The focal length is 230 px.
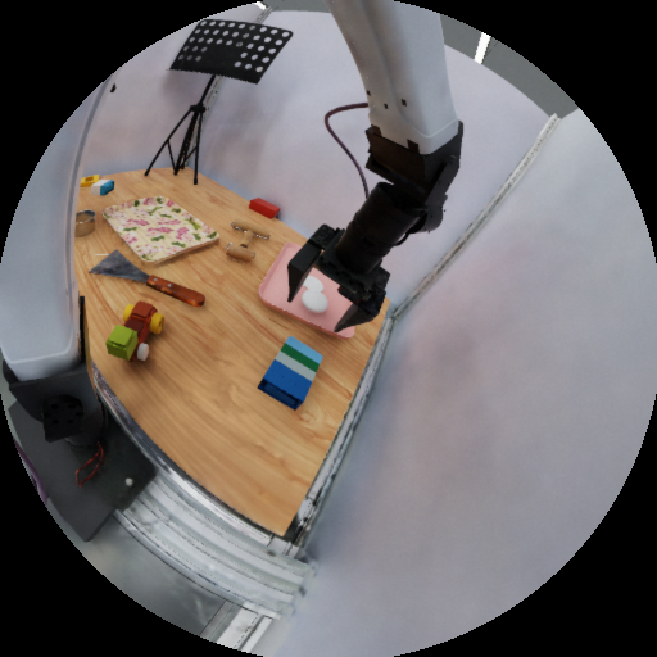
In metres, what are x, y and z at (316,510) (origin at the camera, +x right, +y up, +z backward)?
(-0.018, -0.263, -0.262)

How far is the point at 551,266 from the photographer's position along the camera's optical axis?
0.174 m

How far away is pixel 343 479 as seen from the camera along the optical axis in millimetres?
303

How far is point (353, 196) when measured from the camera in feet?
2.140

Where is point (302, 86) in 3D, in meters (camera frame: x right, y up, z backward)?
(-0.092, 0.850, -0.484)

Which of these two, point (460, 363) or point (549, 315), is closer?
point (549, 315)

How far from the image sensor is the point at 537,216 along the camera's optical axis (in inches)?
9.70

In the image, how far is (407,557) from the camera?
0.108m

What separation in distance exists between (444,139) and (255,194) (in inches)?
32.80

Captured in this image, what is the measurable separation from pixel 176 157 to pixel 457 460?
53.50 inches

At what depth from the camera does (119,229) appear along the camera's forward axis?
335mm

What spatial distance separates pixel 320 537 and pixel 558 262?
44.7cm

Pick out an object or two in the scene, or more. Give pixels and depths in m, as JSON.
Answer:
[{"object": "red toy car", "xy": [140, 321], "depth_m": 0.239}, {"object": "scraper", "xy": [122, 267], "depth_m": 0.290}, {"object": "floral tray", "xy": [141, 218], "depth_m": 0.393}, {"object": "wooden rolling pin", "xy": [243, 254], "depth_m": 0.466}, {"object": "black music stand", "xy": [196, 109], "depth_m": 0.453}]

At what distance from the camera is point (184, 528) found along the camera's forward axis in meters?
0.142

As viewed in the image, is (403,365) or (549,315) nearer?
(549,315)

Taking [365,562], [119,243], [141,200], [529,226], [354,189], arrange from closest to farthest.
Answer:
[365,562] → [529,226] → [119,243] → [141,200] → [354,189]

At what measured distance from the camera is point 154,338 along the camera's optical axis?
26.6cm

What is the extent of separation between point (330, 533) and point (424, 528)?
148mm
